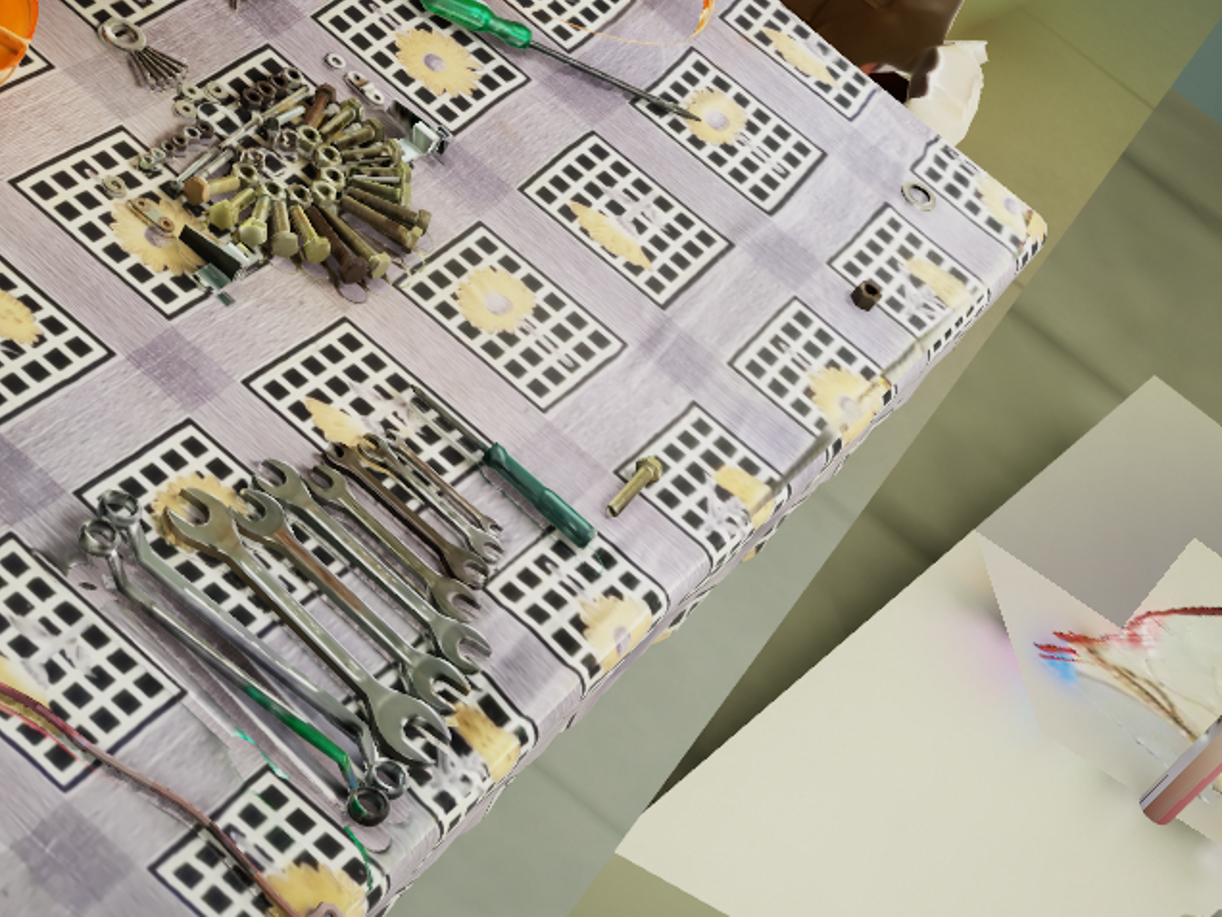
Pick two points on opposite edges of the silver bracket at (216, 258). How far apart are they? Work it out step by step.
True size ≈ 4.6 cm
Edge pixels: (184, 226), (236, 278)
Apparent size = sqrt((236 - 184)^2 + (278 - 226)^2) = 74 px
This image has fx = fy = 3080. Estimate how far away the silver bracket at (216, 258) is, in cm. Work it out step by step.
Distance = focal length * true size / apparent size = 3080 * 4.6 / 74 = 191.5 cm
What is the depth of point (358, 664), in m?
1.729
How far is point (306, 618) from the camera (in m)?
1.734
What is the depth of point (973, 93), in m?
2.544
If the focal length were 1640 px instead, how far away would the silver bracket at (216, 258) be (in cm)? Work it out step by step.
Distance = focal length * true size / apparent size = 1640 * 4.6 / 74 = 101.9 cm
